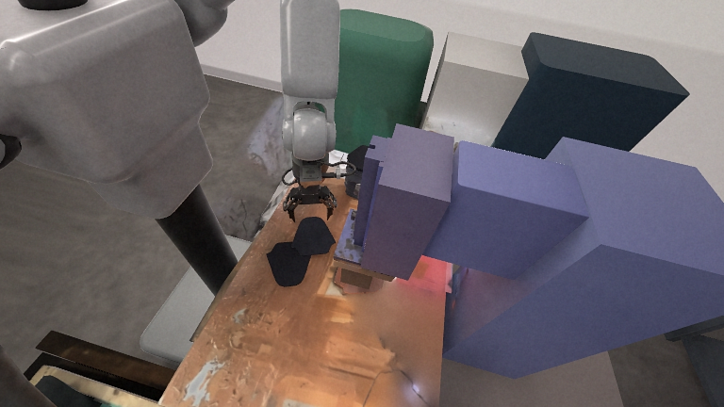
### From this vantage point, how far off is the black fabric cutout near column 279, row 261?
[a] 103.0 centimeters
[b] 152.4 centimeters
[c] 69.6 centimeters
c

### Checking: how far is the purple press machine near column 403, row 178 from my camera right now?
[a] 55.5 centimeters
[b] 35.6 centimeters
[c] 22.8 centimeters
b

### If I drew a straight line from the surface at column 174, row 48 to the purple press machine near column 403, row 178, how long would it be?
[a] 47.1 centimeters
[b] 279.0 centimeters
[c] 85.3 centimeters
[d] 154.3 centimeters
a

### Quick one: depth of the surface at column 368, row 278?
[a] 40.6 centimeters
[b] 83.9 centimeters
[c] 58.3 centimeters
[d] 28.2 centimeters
c

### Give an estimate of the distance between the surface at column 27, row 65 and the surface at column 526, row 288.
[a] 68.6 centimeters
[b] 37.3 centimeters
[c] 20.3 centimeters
a

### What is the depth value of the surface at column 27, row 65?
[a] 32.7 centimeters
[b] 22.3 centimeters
a

